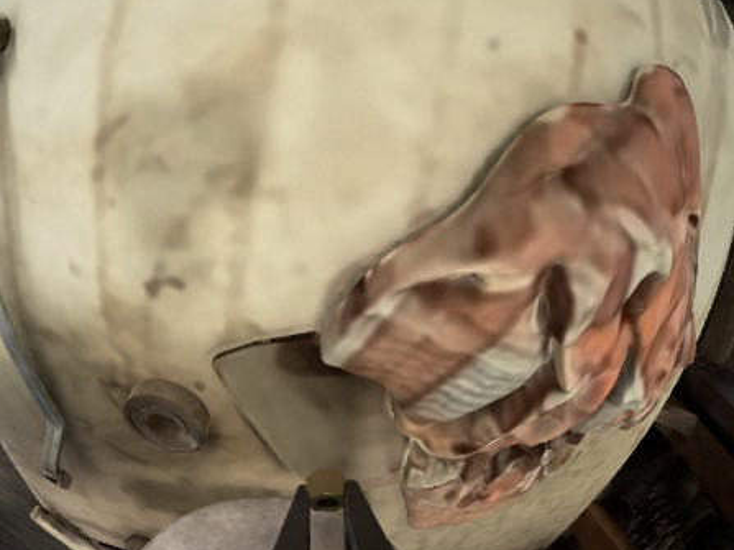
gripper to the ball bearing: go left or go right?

left

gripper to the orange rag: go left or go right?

right

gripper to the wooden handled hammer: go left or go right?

left

